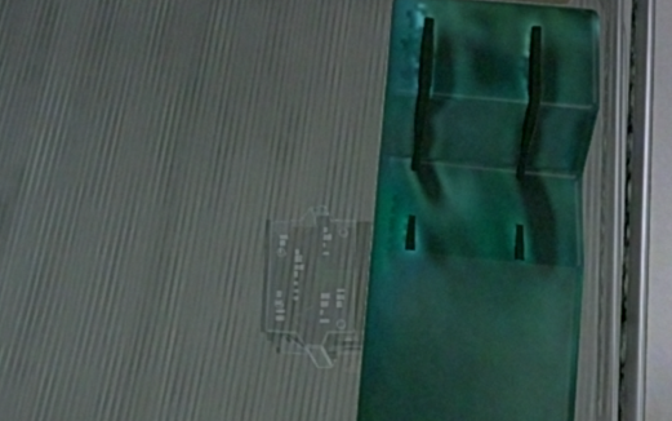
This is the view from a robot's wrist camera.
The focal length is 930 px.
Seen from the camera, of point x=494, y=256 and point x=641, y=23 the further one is point x=641, y=23.
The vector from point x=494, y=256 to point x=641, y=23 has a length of 9.3 cm.
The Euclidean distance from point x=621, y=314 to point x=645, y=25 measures 7.7 cm.
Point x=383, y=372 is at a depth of 18.3 cm.
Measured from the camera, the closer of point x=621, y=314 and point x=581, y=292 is point x=581, y=292.
